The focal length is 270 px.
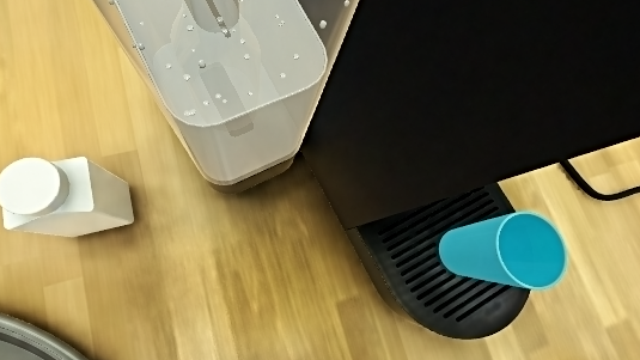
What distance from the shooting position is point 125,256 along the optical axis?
6.94 inches

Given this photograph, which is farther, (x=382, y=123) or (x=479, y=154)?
(x=382, y=123)

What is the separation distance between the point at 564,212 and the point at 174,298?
344 mm

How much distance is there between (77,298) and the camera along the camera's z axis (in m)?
0.161

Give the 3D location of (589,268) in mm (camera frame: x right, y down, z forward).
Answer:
(230, 81, 269)

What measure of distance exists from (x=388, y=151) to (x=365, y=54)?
0.134ft

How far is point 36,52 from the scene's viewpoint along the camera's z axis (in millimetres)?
203

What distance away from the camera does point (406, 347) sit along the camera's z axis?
209 millimetres

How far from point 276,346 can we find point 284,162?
0.135 m

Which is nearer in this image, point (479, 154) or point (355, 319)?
point (479, 154)

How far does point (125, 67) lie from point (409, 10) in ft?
0.772

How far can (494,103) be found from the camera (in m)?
0.081

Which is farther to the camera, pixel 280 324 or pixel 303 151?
pixel 303 151

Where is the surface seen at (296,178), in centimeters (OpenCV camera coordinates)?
(-2.4, 0.1, 22.6)

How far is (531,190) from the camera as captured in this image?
27.8 centimetres

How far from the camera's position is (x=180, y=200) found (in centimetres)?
19.8

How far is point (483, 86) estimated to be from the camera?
0.082 metres
